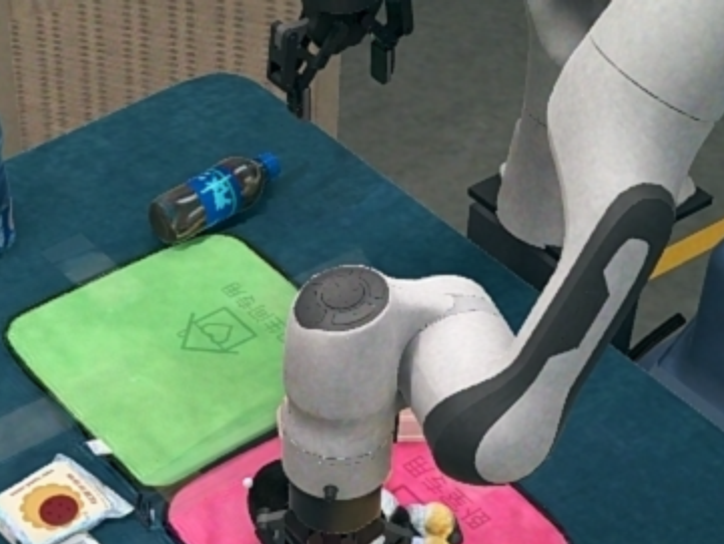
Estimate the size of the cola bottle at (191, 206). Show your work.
Physical size ~ 14.7 cm
Edge pixels: (151, 226), (266, 169)
Size in the image = sqrt((266 - 151)**2 + (226 - 169)**2) = 128 px
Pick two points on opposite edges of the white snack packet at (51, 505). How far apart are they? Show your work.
Physical size ~ 10.8 cm
Edge pixels: (0, 533), (99, 480)
Size in the image = sqrt((99 - 0)**2 + (533 - 480)**2) = 112 px
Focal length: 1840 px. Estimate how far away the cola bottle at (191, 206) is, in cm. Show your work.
Distance from the camera = focal length * physical size / size in the image = 1840 * 14.7 / 128 = 211.3 cm
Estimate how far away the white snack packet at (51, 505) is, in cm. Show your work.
Distance from the camera = focal length * physical size / size in the image = 1840 * 10.8 / 112 = 177.4 cm
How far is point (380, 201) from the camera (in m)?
2.03
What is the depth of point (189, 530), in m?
1.68
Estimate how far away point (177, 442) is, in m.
1.77
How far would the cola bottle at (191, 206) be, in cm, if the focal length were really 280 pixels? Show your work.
Distance from the camera = focal length * physical size / size in the image = 280 * 14.7 / 128 = 32.2 cm
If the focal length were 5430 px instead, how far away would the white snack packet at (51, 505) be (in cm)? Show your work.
Distance from the camera = focal length * physical size / size in the image = 5430 * 10.8 / 112 = 523.6 cm
